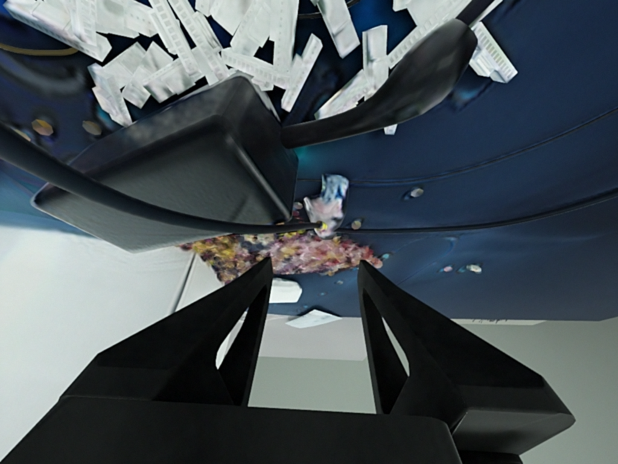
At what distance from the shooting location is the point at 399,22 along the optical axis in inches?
3.34

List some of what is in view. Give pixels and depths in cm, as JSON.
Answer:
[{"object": "dark grey power adapter", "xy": [207, 168], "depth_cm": 8.2}, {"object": "yellow rubber band", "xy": [72, 50], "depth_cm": 9.5}, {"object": "pale flat sheet", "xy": [312, 319], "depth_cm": 44.6}]

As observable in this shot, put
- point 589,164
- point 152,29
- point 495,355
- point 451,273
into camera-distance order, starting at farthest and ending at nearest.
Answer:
1. point 451,273
2. point 589,164
3. point 152,29
4. point 495,355

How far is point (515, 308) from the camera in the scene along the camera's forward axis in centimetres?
36.7

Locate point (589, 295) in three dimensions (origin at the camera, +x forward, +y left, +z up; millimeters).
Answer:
(305, -405, -92)

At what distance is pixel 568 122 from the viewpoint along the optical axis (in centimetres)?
11.3

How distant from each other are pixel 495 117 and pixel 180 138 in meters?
0.152

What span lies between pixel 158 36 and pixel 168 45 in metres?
0.021

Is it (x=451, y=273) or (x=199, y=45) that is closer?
(x=199, y=45)

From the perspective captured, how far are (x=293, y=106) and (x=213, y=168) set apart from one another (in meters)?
0.060

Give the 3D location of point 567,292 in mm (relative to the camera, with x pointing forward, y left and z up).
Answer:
(298, -364, -85)

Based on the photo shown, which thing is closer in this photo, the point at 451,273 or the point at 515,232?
the point at 515,232

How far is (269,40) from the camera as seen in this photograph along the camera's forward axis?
9.1cm

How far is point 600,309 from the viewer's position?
13.83 inches

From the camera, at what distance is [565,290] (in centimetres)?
29.5

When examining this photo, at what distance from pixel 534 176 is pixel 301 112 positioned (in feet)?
0.527

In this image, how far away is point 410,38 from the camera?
0.270 ft

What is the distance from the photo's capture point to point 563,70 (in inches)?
3.74
